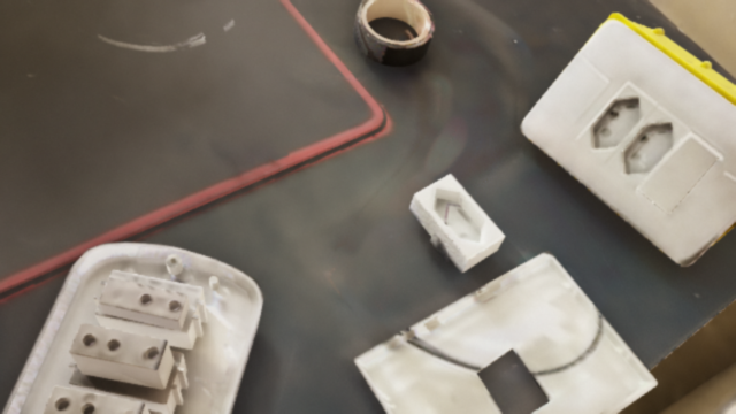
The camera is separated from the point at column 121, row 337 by 293 millimeters.
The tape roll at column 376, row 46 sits 445 millimeters from the camera.
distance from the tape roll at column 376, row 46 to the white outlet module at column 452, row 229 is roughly 122 millimeters
